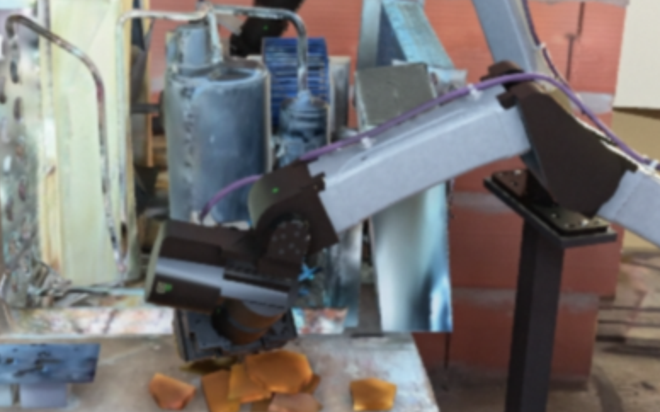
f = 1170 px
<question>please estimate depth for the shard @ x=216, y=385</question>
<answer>1.13 metres or so.</answer>
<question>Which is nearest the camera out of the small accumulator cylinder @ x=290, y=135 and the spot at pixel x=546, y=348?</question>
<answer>That's the small accumulator cylinder @ x=290, y=135.</answer>
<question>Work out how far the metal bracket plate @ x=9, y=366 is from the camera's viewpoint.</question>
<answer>Somewhere near 1.10 metres.</answer>
